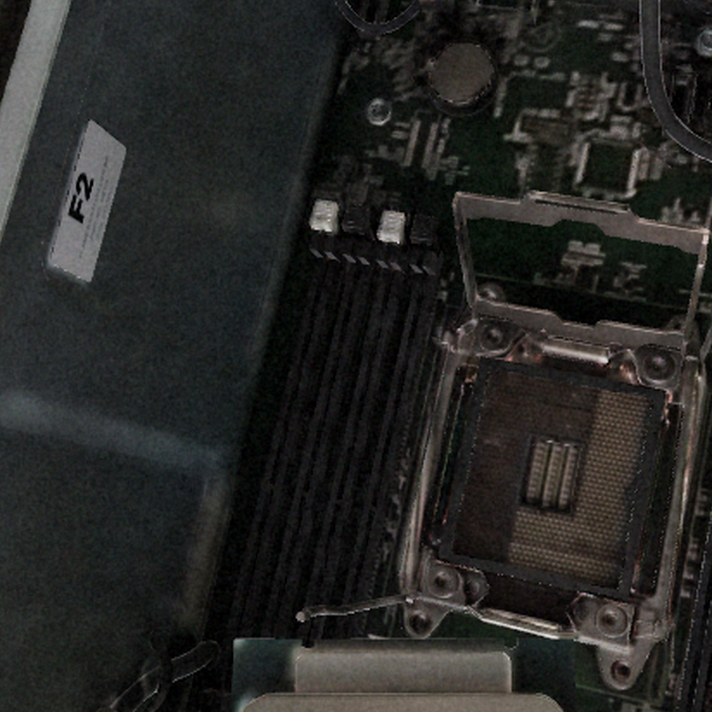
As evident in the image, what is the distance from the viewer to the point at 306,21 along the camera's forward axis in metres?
0.309

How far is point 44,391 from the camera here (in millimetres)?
214

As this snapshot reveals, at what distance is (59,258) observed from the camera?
8.37 inches

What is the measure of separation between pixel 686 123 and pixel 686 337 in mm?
67

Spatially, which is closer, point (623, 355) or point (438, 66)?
point (623, 355)

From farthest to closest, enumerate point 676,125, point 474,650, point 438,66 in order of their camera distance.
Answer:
1. point 438,66
2. point 676,125
3. point 474,650

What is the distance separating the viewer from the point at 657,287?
29.8 centimetres

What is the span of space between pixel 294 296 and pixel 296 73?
65 mm

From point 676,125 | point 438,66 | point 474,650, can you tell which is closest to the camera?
point 474,650

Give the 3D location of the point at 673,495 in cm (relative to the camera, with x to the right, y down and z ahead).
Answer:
(8.6, 3.8, 28.4)

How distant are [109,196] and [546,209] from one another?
9.5cm

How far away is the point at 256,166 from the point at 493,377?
8.8 centimetres

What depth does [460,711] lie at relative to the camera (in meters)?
0.133

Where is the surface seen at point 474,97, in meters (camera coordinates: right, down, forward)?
(0.036, -0.077, 0.316)

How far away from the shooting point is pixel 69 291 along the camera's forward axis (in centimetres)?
21.8

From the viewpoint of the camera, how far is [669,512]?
0.930 ft

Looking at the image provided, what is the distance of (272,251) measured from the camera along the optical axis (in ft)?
1.035

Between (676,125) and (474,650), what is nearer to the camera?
(474,650)

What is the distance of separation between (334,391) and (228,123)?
8.3cm

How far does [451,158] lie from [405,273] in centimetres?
3.9

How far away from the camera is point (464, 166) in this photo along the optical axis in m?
0.320

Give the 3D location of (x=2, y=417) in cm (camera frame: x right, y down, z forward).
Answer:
(-6.7, 1.2, 20.9)
